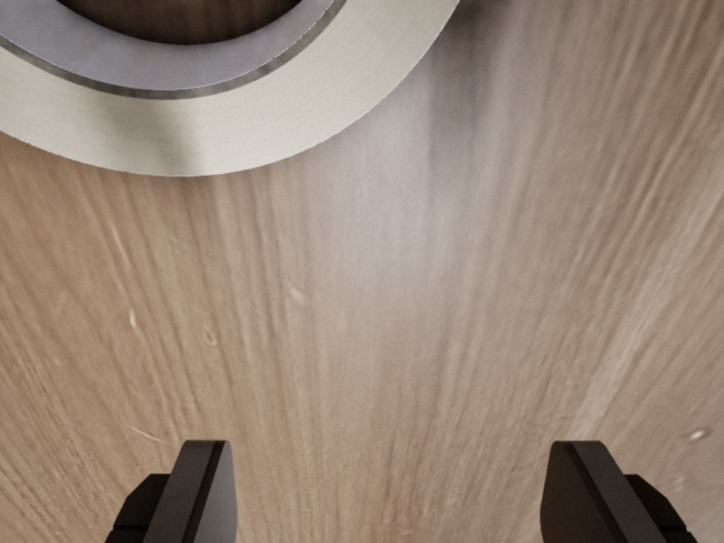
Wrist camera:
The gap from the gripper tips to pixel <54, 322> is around 5.1 inches.
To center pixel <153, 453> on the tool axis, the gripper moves 3.3 inches to the left and 3.3 inches down.
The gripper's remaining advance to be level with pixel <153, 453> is 4.3 inches.
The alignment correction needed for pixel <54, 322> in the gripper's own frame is 3.9 inches to the left and 0.5 inches down.
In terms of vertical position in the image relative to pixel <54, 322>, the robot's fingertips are further down.
